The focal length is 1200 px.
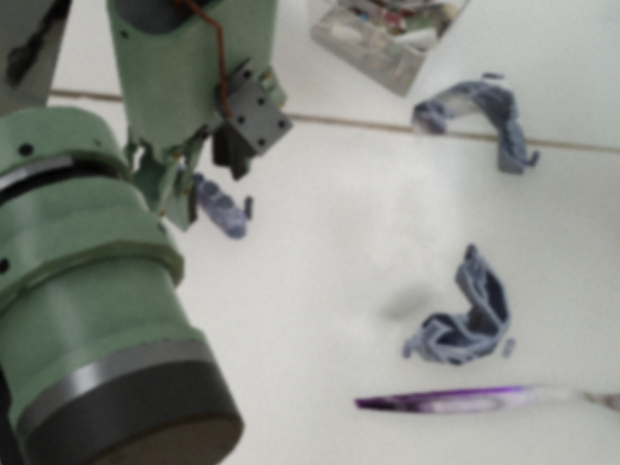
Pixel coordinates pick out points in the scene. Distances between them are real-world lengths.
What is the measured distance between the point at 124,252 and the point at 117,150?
0.043 metres

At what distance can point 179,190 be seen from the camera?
0.678m

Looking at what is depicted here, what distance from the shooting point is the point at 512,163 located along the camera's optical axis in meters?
0.783

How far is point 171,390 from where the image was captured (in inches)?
11.78

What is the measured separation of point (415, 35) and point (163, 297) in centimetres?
52.9

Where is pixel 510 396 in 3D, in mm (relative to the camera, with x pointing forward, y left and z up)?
(703, -116, -95)

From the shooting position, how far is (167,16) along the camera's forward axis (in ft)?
1.824

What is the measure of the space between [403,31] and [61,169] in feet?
1.786

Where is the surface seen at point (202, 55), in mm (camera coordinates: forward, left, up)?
(582, 53, 87)

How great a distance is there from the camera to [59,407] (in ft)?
0.977

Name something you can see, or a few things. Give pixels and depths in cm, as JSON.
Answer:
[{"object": "clear plastic box", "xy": [384, 66], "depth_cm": 80.0}]

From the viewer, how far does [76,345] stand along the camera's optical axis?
304mm

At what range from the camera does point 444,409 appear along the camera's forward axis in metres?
0.700

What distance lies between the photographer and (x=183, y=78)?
582 millimetres
